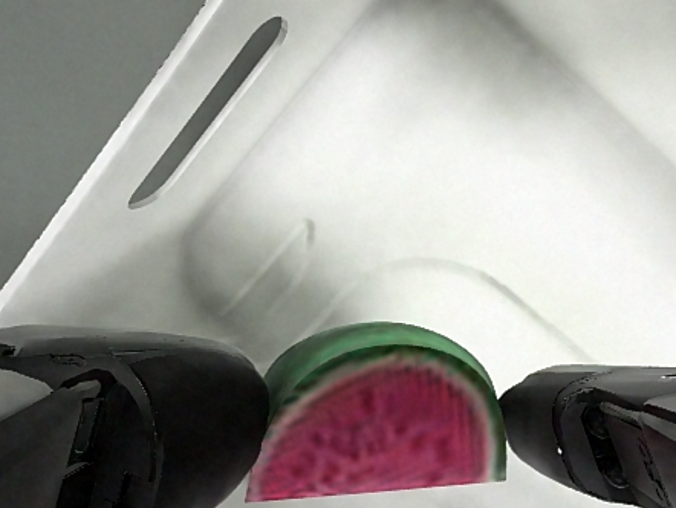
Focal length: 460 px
which one is more distant the surface at (519, 221) or the surface at (3, 227)
the surface at (3, 227)
The surface at (384, 293) and the surface at (109, 179): which one is nearer to the camera?
the surface at (109, 179)
please estimate depth for the surface at (635, 470)
In mm, please.
65 mm
What's the distance to the surface at (25, 9) from the camera position, in mm?
191 mm
